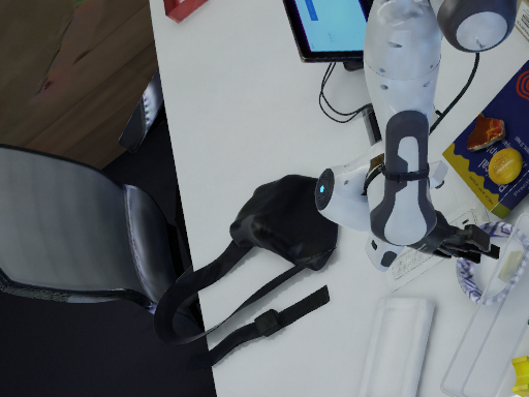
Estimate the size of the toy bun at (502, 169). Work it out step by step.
Real size ≈ 6.9 cm
Opposite edges: (496, 183), (513, 148)
Size in pixels = √((513 - 496)² + (183 - 148)²) = 39 px
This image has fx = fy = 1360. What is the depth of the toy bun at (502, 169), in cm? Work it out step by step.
Depth = focal length · real size / size in pixels = 1360 · 6.9 / 39 = 240.6 cm
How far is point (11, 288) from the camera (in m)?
2.990
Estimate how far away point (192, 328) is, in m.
3.314
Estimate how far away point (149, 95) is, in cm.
343.7
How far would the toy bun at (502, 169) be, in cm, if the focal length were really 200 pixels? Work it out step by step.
Depth = focal length · real size / size in pixels = 200 · 6.9 / 39 = 35.4 cm
